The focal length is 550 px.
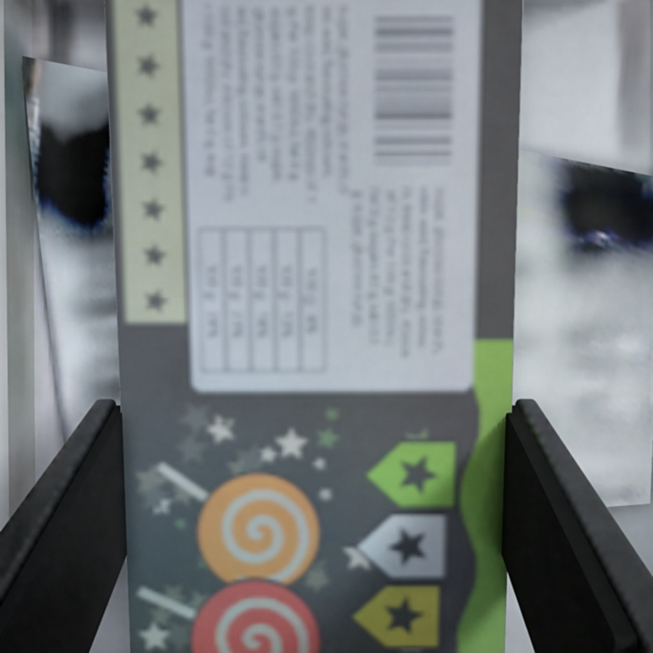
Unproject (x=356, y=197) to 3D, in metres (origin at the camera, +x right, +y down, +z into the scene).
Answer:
(0.006, -0.025, 0.109)

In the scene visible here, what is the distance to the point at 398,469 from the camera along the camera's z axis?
0.114 m

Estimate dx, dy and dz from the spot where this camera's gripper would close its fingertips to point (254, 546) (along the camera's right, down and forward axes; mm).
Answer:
(-13, 17, -7)

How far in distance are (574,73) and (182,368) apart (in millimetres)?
129

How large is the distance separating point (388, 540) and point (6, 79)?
144mm

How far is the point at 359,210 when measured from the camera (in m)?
0.109

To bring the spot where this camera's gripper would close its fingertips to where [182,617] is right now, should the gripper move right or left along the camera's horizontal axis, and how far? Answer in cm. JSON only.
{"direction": "left", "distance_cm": 2.8}

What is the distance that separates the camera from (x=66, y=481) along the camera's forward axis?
0.094 m

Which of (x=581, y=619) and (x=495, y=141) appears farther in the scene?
(x=495, y=141)

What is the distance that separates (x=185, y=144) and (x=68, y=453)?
6.2cm

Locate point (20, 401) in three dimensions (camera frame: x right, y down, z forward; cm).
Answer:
(-8.4, 2.1, 15.2)

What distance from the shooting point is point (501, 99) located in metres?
0.107

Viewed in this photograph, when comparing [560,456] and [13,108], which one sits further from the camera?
[13,108]

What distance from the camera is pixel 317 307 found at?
4.36 inches

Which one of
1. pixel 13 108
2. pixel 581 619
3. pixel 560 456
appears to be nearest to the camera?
pixel 581 619

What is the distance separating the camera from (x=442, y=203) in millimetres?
109

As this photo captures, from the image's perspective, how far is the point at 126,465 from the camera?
11.4 cm

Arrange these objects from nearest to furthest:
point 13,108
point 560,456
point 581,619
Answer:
point 581,619 < point 560,456 < point 13,108

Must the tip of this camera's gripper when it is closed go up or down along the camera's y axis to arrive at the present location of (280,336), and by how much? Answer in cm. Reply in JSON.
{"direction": "up", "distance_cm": 2.7}

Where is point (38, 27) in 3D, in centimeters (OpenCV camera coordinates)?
(-7.8, -8.1, 15.0)

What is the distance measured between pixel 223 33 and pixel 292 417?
0.249ft

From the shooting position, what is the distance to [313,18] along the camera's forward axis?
0.346 feet

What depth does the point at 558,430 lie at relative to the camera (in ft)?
0.495

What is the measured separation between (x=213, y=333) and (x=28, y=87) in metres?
0.092

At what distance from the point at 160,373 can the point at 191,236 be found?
2.8cm

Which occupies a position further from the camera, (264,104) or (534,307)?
(534,307)

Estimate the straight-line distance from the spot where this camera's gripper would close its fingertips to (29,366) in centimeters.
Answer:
9.0
